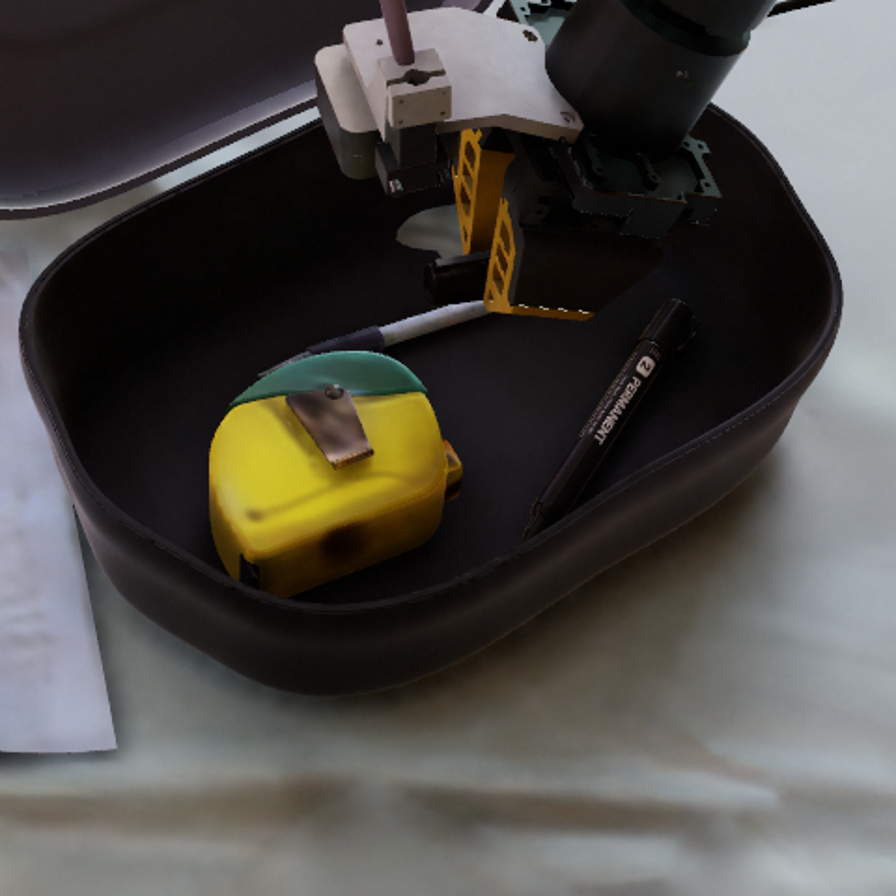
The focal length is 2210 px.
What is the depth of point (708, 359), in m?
0.877
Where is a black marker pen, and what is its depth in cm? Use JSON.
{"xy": [671, 323], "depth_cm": 86.7}
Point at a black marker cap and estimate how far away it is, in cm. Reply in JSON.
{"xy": [458, 288], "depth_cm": 81.0}
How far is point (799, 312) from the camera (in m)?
0.849
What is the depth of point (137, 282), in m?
0.817
